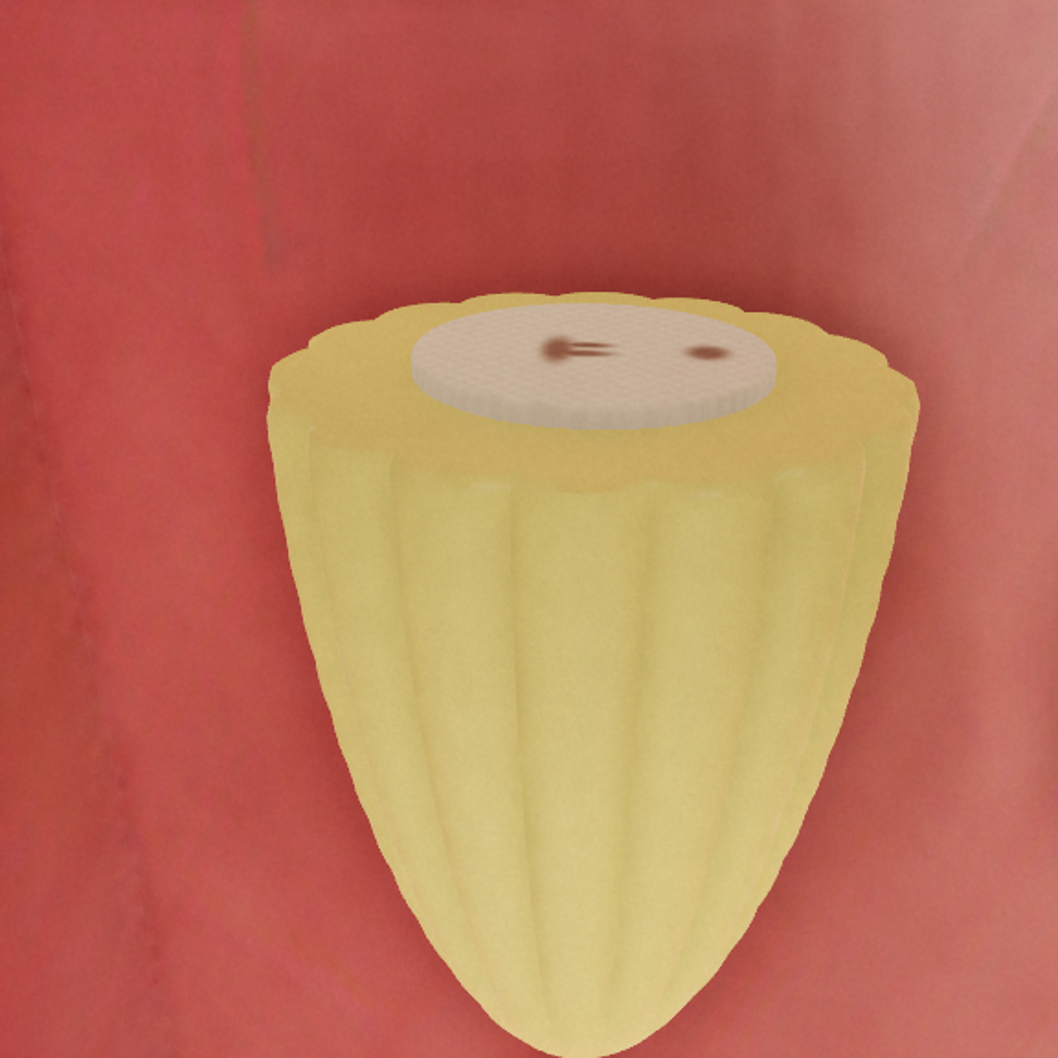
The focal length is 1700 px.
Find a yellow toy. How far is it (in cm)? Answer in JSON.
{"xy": [480, 528], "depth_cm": 7.3}
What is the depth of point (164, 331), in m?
0.104
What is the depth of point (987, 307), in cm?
10.2
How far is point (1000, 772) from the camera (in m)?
0.107
